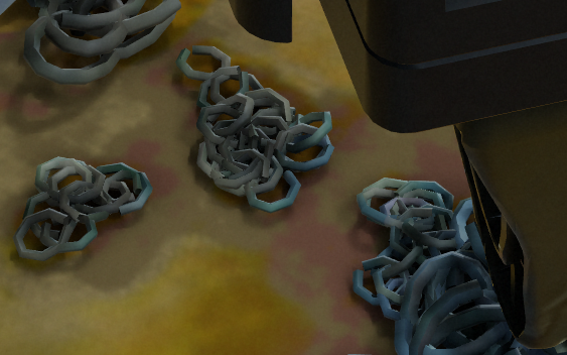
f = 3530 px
(1) Under 20 cm from the camera, the surface at x=160, y=46?
Solution: no
(2) Under 20 cm from the camera, the surface at x=535, y=193?
Solution: no
(3) Under 70 cm from the camera, the surface at x=300, y=312?
Solution: yes
(4) Under 90 cm from the camera, the surface at x=352, y=310?
Solution: yes
(5) Under 23 cm from the camera, the surface at x=561, y=240?
Solution: no
(6) Under 120 cm from the camera, the surface at x=41, y=220?
Solution: yes
(7) If I'm looking through this camera, how far away is the surface at x=189, y=328? Roughly is fine. Use a full sentence.
Solution: The distance between the lens and the surface at x=189, y=328 is 51 cm.
